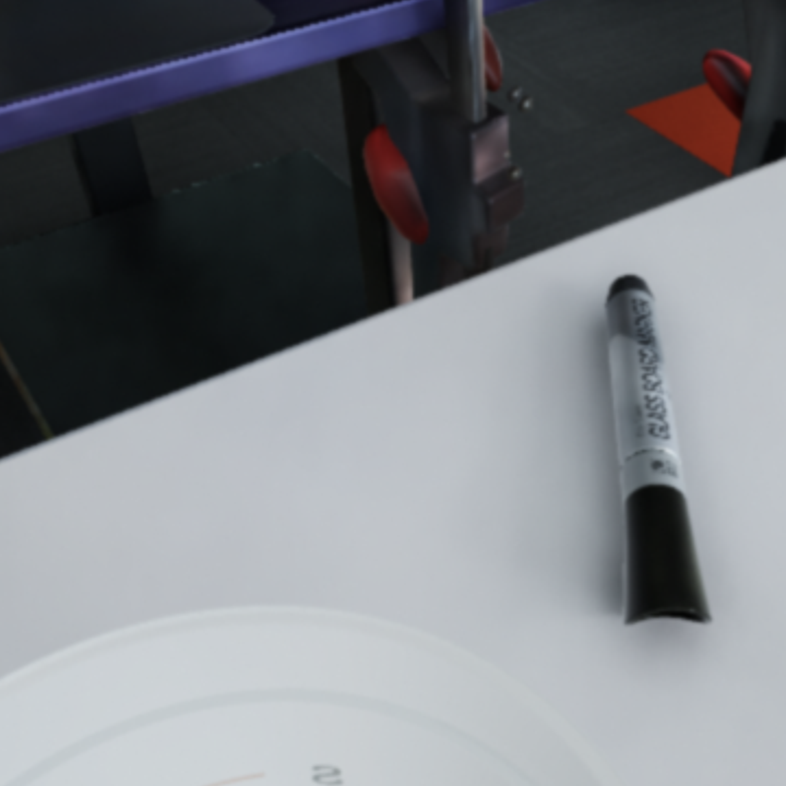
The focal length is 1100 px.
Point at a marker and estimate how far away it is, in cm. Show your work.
Pixel: (634, 335)
Endpoints: (613, 392), (667, 387)
Span in pixels = √((667 - 613)² + (392 - 387)²) = 54 px
Real span ≈ 1.5 cm
Distance from the camera = focal length · real span / span in pixels = 1100 · 1.5 / 54 = 30.6 cm
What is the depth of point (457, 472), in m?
0.30
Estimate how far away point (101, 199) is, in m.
1.50
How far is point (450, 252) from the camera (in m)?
0.47
